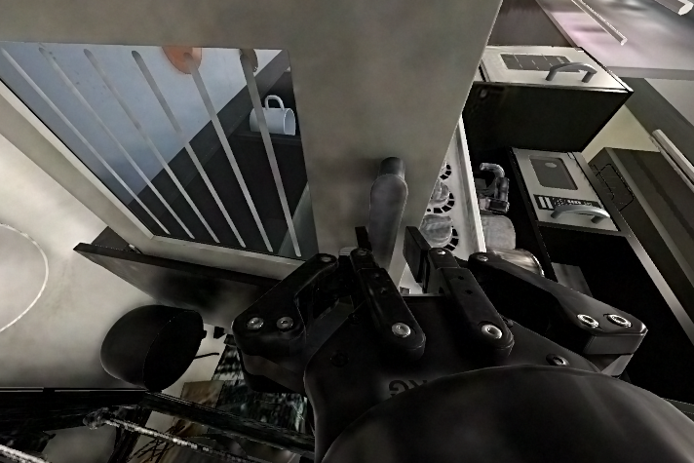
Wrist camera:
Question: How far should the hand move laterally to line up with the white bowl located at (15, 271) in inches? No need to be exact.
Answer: About 15 inches left, I think.

